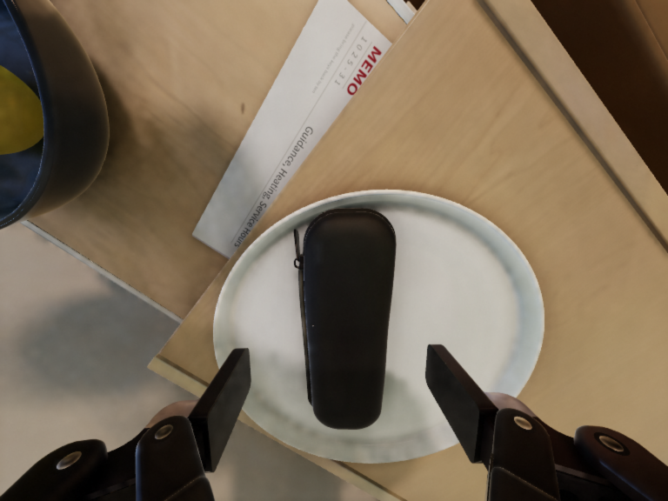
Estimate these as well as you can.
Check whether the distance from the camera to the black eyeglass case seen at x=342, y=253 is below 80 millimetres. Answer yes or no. no
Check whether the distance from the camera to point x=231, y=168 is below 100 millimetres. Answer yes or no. no
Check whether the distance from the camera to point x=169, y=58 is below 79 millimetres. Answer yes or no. no
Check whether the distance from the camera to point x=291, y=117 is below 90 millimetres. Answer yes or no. no
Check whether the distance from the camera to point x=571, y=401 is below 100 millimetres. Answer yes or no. no
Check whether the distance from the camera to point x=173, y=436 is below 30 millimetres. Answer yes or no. no
